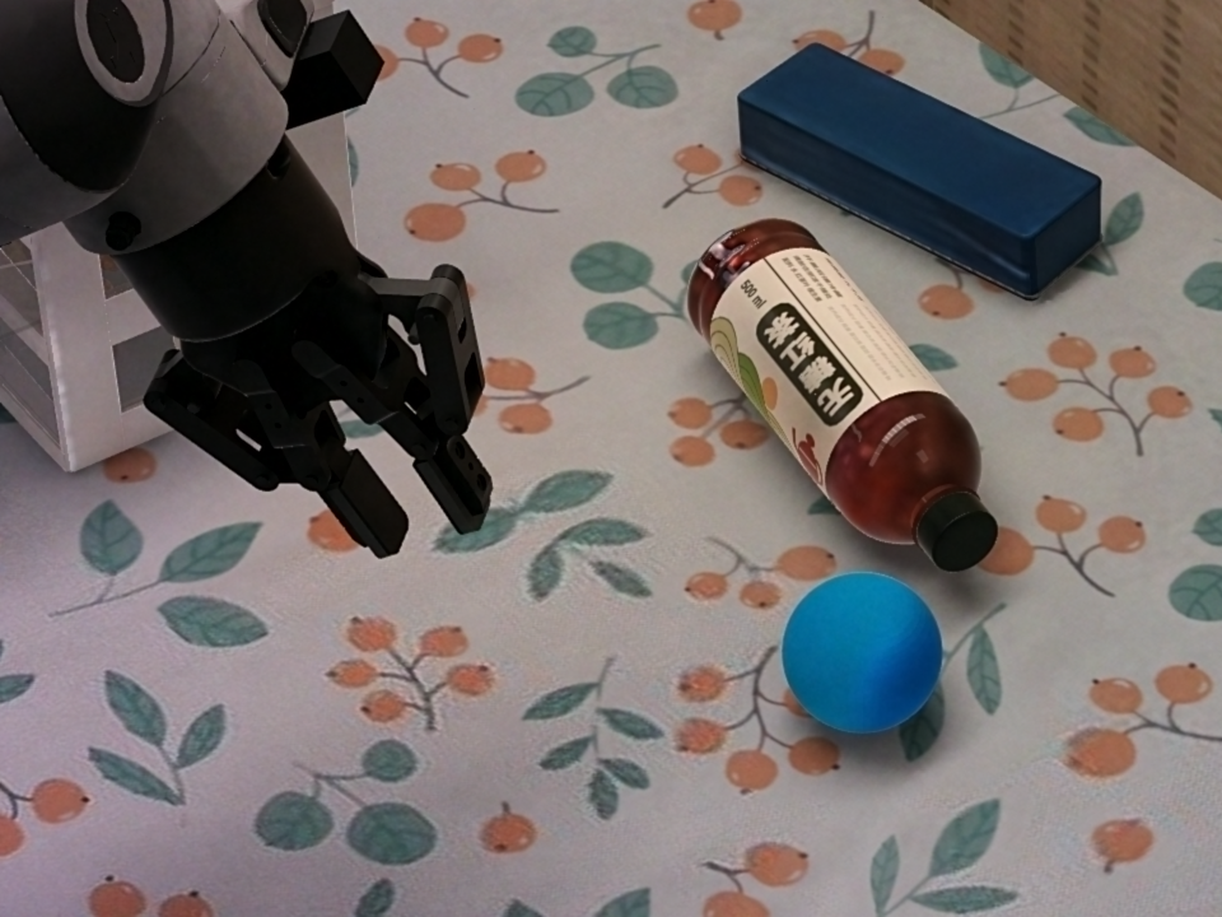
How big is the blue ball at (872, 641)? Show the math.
True span ≈ 6.3 cm
Edges: (805, 709), (918, 596)
Span in the image = √((918 − 805)² + (709 − 596)²) = 160 px
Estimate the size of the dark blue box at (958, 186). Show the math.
True span ≈ 17.3 cm
Edges: (751, 84), (1090, 251)
Span in the image = √((1090 − 751)² + (251 − 84)²) = 378 px
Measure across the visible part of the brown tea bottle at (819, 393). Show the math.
True span ≈ 6.4 cm
Edges: (775, 431), (894, 331)
Span in the image = √((894 − 775)² + (431 − 331)²) = 155 px
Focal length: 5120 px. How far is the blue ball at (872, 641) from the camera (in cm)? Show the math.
Depth = focal length × true span ÷ span in the image = 5120 × 6.3 ÷ 160 = 201.6 cm
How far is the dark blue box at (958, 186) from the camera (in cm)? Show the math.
Depth = focal length × true span ÷ span in the image = 5120 × 17.3 ÷ 378 = 234.3 cm
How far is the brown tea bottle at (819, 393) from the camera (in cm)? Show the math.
Depth = focal length × true span ÷ span in the image = 5120 × 6.4 ÷ 155 = 211.4 cm
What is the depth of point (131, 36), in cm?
166.8
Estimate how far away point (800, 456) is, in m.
2.11
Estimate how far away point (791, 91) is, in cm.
228.2
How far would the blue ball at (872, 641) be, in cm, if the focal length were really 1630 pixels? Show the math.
Depth = focal length × true span ÷ span in the image = 1630 × 6.3 ÷ 160 = 64.2 cm
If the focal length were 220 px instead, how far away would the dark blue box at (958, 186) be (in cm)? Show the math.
Depth = focal length × true span ÷ span in the image = 220 × 17.3 ÷ 378 = 10.1 cm
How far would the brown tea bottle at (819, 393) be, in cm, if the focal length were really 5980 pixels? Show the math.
Depth = focal length × true span ÷ span in the image = 5980 × 6.4 ÷ 155 = 246.9 cm
